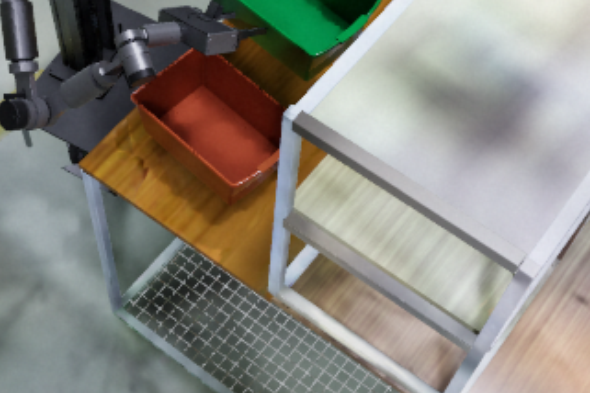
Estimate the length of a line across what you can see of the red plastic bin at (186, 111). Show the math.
True size ≈ 23.8 cm
Edge pixels: (178, 161), (249, 80)
Size in pixels = √((249 − 178)² + (161 − 80)²) = 108 px
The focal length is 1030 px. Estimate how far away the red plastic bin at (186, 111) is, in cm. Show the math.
Depth = focal length × true size ÷ size in pixels = 1030 × 23.8 ÷ 108 = 227.0 cm
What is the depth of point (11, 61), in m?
2.08
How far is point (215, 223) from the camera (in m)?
2.23
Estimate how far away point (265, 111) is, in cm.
227.2
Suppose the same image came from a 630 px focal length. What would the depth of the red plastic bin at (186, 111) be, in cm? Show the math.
Depth = focal length × true size ÷ size in pixels = 630 × 23.8 ÷ 108 = 138.8 cm
